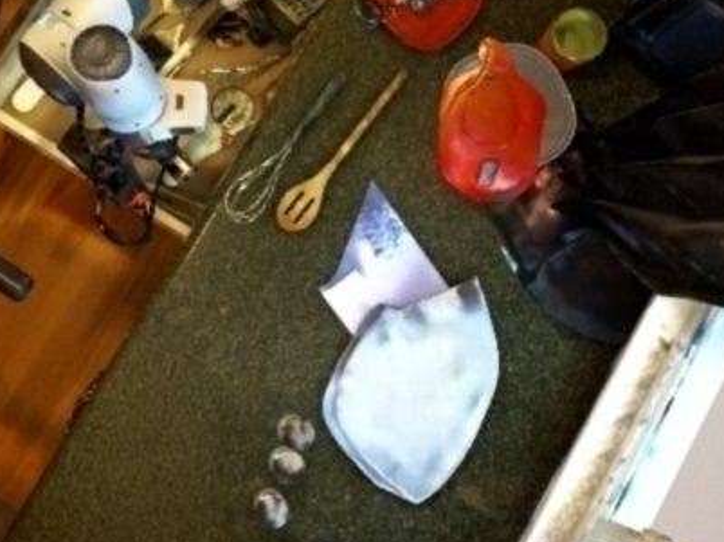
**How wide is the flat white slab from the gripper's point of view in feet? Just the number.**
0.7

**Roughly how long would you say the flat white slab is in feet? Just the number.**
1.0

